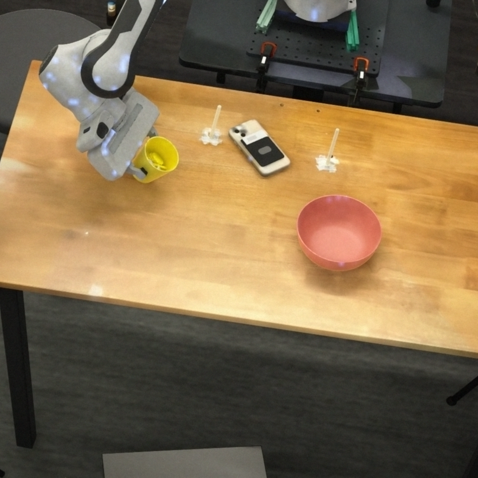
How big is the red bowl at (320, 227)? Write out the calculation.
Real size ≈ 16.8 cm
Edges: (297, 232), (381, 232)
Size in the image = 381 - 297 = 84 px
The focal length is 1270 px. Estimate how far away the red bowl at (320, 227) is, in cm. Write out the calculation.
Depth = focal length × real size / size in the image = 1270 × 16.8 / 84 = 254.0 cm
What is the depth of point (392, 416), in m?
3.207
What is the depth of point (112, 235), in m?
2.523
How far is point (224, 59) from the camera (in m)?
2.848
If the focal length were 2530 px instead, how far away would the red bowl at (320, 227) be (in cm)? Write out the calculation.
Depth = focal length × real size / size in the image = 2530 × 16.8 / 84 = 506.0 cm
